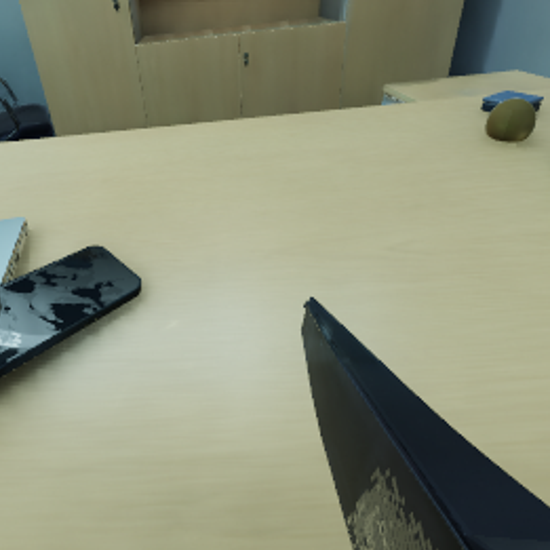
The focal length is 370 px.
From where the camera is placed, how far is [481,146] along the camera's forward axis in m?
0.577

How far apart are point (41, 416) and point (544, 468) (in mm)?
289

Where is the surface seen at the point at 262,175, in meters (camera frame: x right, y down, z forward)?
(-0.022, -0.142, 0.502)

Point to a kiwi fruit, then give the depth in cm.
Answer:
[515, 121], 56.2 cm

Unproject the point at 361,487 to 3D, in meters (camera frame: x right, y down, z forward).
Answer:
(0.013, 0.037, 0.092)

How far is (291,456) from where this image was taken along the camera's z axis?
0.257 metres

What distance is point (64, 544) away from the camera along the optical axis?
21.1 cm

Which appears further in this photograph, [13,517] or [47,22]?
[47,22]

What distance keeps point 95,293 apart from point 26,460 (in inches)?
4.70

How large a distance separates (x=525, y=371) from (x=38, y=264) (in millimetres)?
403

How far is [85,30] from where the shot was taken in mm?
1279

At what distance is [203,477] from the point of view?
0.242m

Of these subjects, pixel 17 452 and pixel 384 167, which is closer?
pixel 17 452

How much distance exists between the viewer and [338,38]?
1.585m

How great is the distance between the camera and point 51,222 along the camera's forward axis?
0.403 m

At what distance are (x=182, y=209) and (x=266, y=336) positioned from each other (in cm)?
20.0

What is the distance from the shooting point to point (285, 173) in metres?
0.507

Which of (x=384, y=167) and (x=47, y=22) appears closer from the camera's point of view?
(x=384, y=167)
